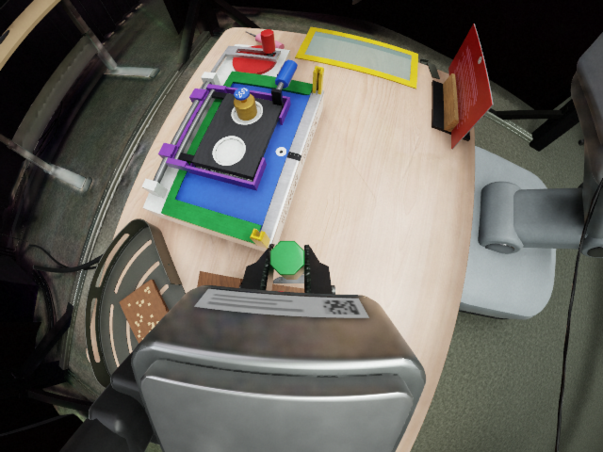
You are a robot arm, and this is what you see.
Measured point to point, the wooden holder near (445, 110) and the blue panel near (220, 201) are 44cm apart.
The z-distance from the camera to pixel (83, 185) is 103cm.
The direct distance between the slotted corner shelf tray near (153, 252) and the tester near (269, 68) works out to 38cm.
